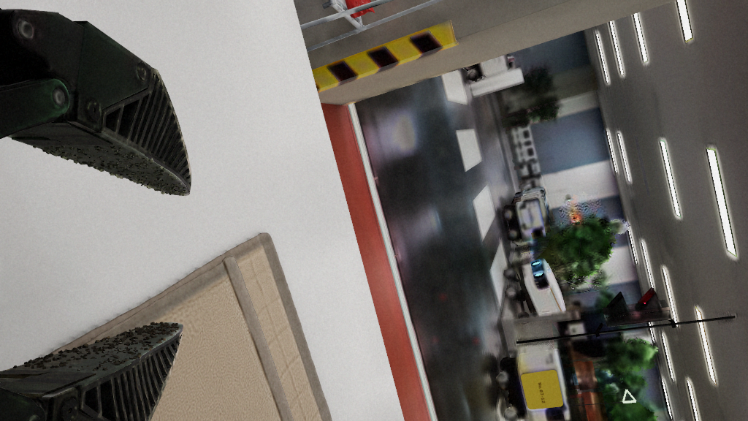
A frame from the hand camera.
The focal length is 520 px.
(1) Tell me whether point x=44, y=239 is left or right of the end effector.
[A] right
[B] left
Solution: B
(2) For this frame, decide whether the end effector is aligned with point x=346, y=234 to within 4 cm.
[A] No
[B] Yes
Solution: B
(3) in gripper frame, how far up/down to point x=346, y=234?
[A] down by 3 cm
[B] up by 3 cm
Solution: B
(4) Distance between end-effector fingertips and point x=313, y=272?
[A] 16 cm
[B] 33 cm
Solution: B
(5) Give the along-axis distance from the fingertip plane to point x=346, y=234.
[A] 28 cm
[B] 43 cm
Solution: B
